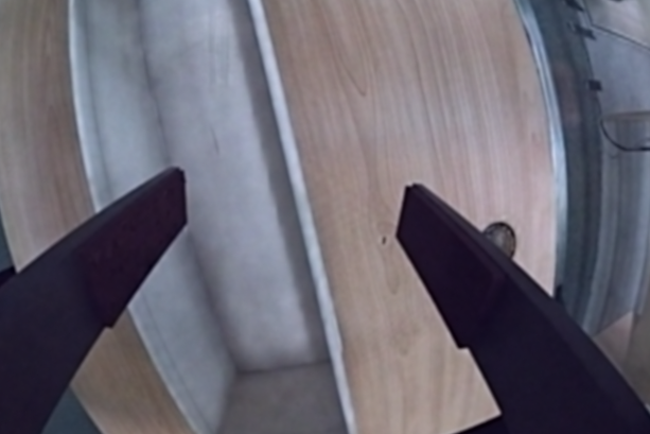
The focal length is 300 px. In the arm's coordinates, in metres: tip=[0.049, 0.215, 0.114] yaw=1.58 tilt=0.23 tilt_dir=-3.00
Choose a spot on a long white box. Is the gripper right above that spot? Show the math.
Long white box: at (215, 77)
Going straight down, the gripper lands at: (296, 194)
Offset right in the image: about -0.065 m
Offset up in the image: about 0.071 m
Image right, in the arm's axes = (cos(yaw), sin(yaw)) = (cos(1.58), sin(1.58)) = (-0.009, 1.000)
Image up, in the arm's axes = (-sin(yaw), cos(yaw)) = (-1.000, -0.009)
Move = offset right * image right + offset up * image up = -0.065 * (-0.009, 1.000) + 0.071 * (-1.000, -0.009) = (-0.070, -0.066) m
New position = tip + move = (0.049, 0.215) + (-0.070, -0.066) = (-0.021, 0.149) m
Distance to move = sqrt((-0.070)^2 + (-0.066)^2) = 0.096 m
Lined up (within 0.02 m)? 0.096 >= 0.02, so no
